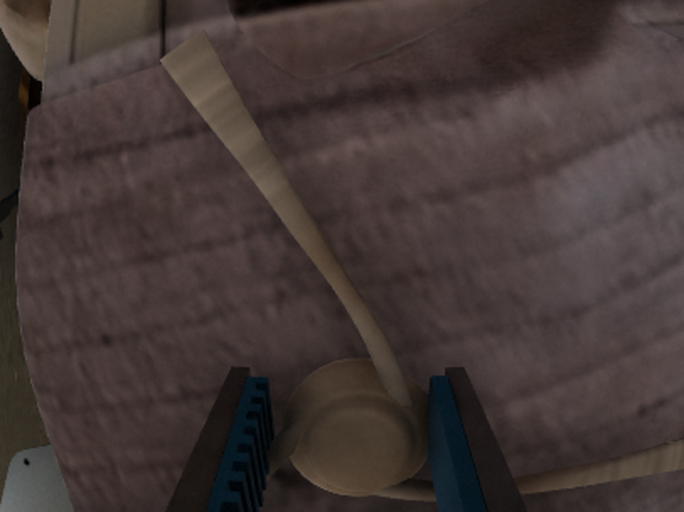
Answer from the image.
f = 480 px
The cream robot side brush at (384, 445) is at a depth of eight centimetres.
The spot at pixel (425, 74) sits eleven centimetres from the camera.
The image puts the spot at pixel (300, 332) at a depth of twelve centimetres.
